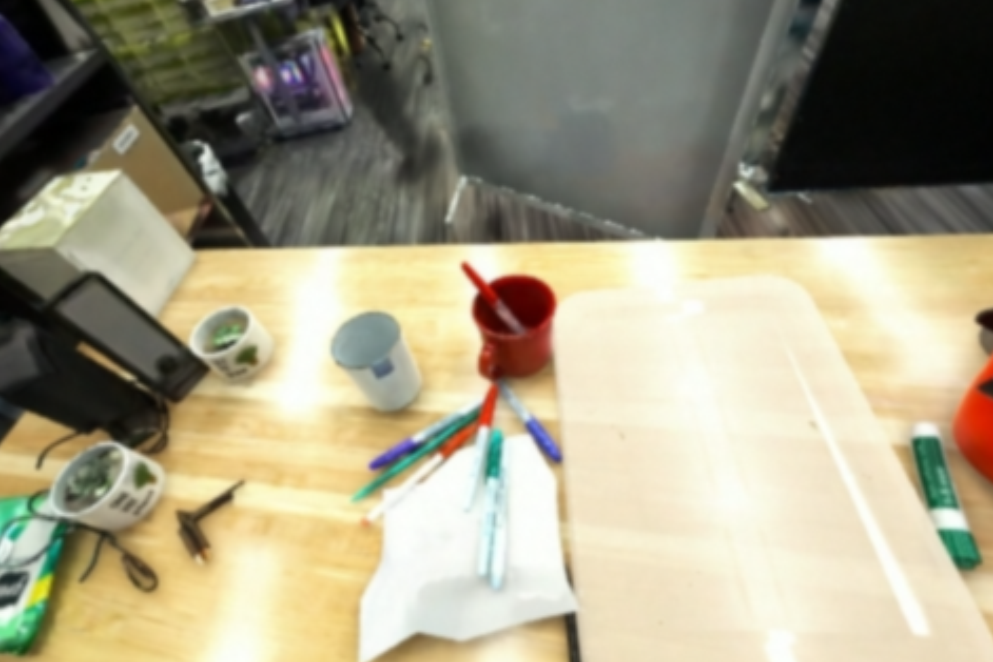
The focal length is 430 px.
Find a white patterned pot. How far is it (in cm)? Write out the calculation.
Position in the image: (121, 473)
Opposite edges: (65, 468), (149, 510)
Size in pixels = √((149 − 65)² + (510 − 468)²) = 94 px
True size ≈ 9.6 cm
Distance = focal length × true size / size in pixels = 430 × 9.6 / 94 = 43.9 cm
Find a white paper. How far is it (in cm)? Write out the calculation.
Position in the image: (437, 534)
Opposite edges: (433, 474), (472, 636)
Size in pixels = √((472 − 433)² + (636 − 474)²) = 167 px
True size ≈ 15.1 cm
Distance = focal length × true size / size in pixels = 430 × 15.1 / 167 = 38.9 cm
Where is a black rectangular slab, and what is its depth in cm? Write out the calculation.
Position in the image: (131, 351)
Opposite edges: (107, 358), (146, 312)
Size in pixels = √((146 − 107)² + (358 − 312)²) = 60 px
True size ≈ 6.5 cm
Distance = focal length × true size / size in pixels = 430 × 6.5 / 60 = 46.6 cm
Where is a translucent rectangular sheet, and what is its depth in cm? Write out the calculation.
Position in the image: (663, 511)
Opposite edges: (569, 531), (918, 501)
Size in pixels = √((918 − 569)² + (531 − 501)²) = 350 px
True size ≈ 27.5 cm
Distance = focal length × true size / size in pixels = 430 × 27.5 / 350 = 33.8 cm
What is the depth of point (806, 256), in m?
0.513
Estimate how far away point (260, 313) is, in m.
0.619
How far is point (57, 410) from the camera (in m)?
0.439
